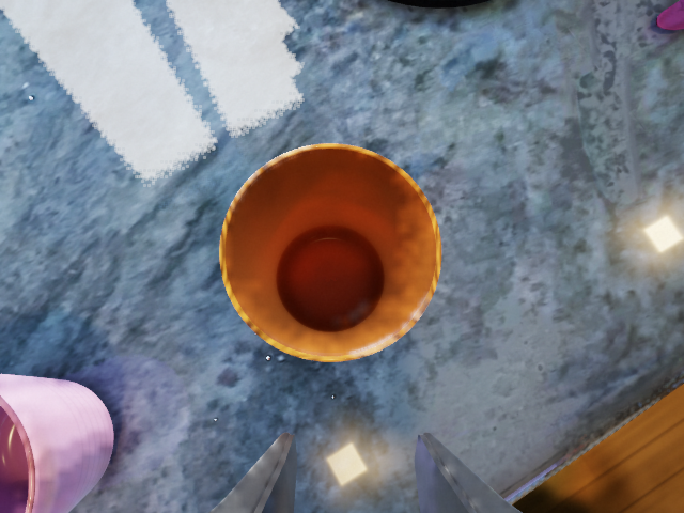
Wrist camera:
The depth of the spot at (583, 322) is twenty-five centimetres.
Seen from the camera, the spot at (197, 105) lies at a depth of twenty-six centimetres.
The distance from the camera to the spot at (264, 456) is nine centimetres.
The estimated depth of the spot at (74, 281) from the camera is twenty-four centimetres.
